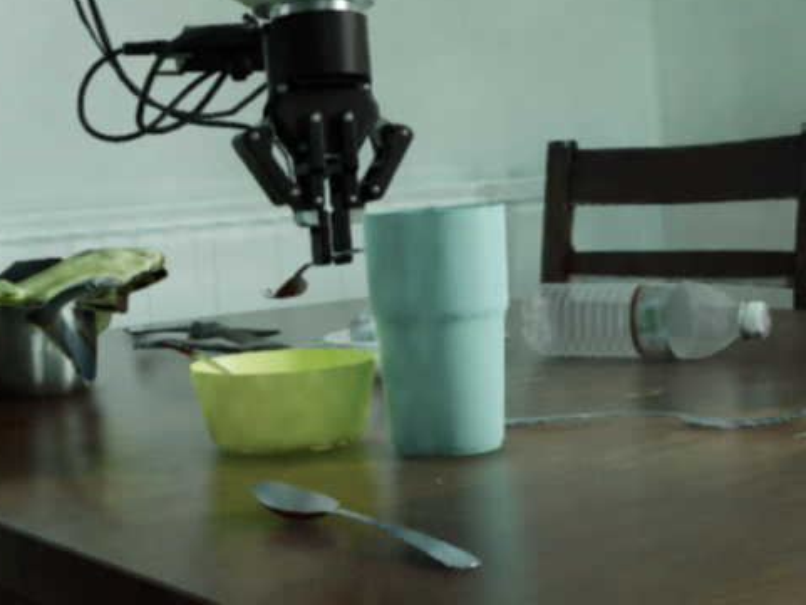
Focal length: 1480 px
The clear water bottle near (x=594, y=329) measures 6.0 cm across.
The overall length of the clear water bottle near (x=594, y=329) works out to 17.5 cm.
The silver pot near (x=17, y=341) and the lime green bowl near (x=332, y=387) sit about 38.9 cm from each other.
The image puts the clear water bottle near (x=594, y=329) at a depth of 121.9 cm.
